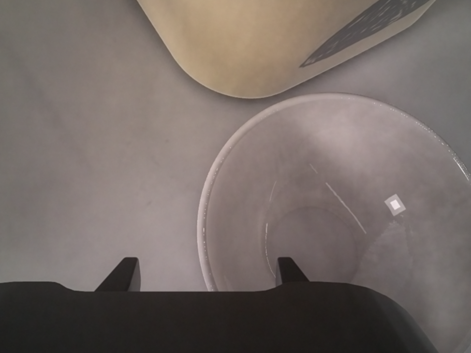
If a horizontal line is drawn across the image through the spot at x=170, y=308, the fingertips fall above it.
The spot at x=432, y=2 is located 0.183 metres from the end effector's fingertips.
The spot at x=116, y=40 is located 0.153 metres from the end effector's fingertips.
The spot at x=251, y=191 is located 0.078 metres from the end effector's fingertips.
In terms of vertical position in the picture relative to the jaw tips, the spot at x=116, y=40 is further up.
